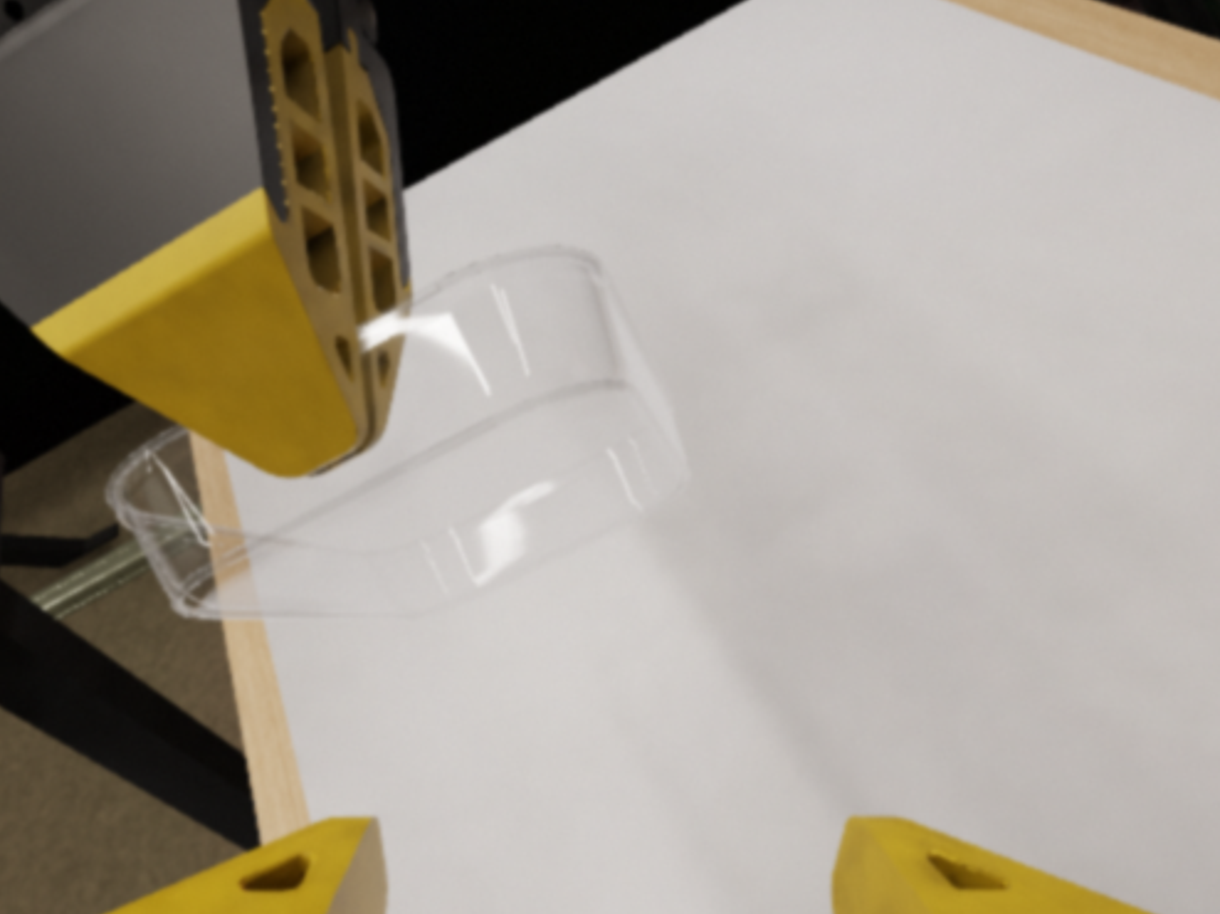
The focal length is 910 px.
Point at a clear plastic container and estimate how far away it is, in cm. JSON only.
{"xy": [500, 401], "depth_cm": 13.3}
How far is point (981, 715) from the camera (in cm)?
28.9
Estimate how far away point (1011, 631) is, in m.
0.302
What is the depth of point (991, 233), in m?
0.415
